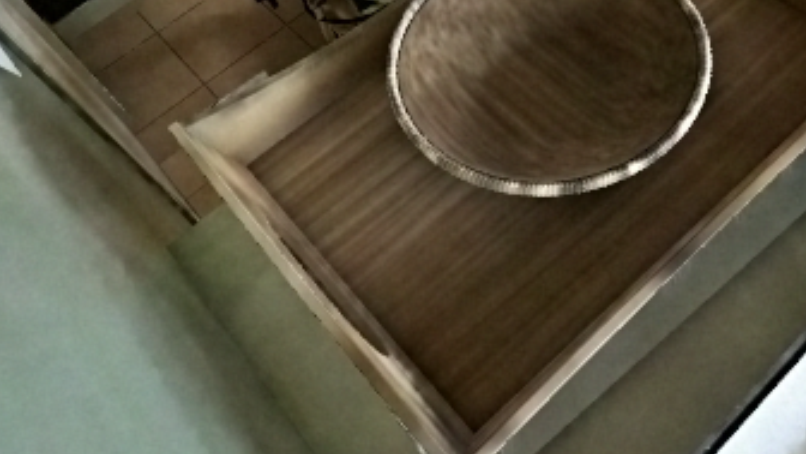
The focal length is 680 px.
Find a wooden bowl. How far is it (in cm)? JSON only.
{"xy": [512, 44], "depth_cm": 59.6}
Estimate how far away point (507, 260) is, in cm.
51.1
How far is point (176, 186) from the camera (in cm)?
214.7
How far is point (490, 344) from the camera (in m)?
0.481
